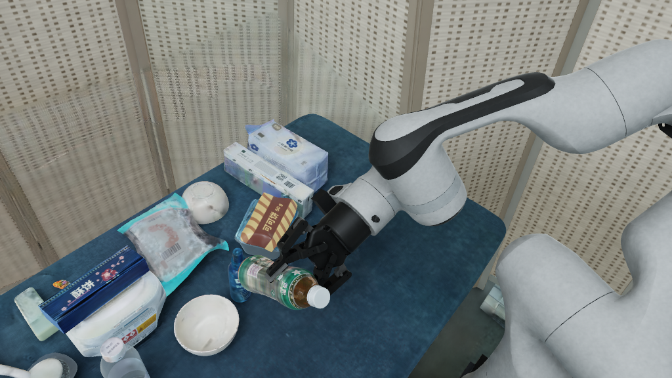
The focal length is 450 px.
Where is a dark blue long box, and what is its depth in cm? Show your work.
Location: (74, 301)
Edge pixels: (85, 273), (105, 303)
Apparent size = sqrt((105 - 85)^2 + (303 - 273)^2) = 36 px
True size ≈ 6.2 cm
Distance = focal length * true size / apparent size = 450 * 6.2 / 36 = 77.5 cm
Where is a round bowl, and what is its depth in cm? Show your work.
Location: (209, 327)
Edge pixels: (174, 325), (238, 325)
Apparent size = 238 - 174 = 64 px
True size ≈ 11.6 cm
Distance = focal length * true size / apparent size = 450 * 11.6 / 64 = 81.6 cm
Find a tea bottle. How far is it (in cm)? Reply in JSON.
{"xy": [294, 295], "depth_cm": 64.8}
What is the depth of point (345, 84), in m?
1.342
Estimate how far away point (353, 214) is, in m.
0.703
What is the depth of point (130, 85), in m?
1.505
